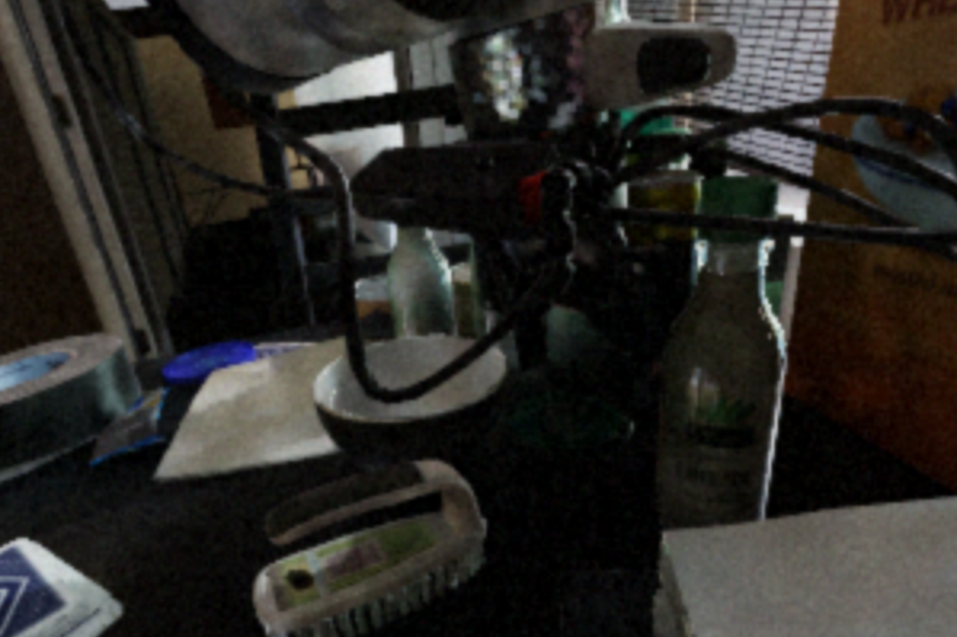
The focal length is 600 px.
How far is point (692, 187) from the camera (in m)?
0.352
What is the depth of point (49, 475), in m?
0.425
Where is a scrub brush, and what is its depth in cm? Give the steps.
Location: (404, 542)
Edge pixels: (253, 597), (476, 507)
Apparent size = sqrt((476 - 253)^2 + (597 - 507)^2) = 240 px
Physical size ≈ 10.2 cm
Depth = focal length * physical size / apparent size = 600 * 10.2 / 240 = 25.5 cm
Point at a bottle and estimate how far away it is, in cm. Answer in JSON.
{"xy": [728, 331], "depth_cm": 23.7}
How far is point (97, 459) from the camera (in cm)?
41.9
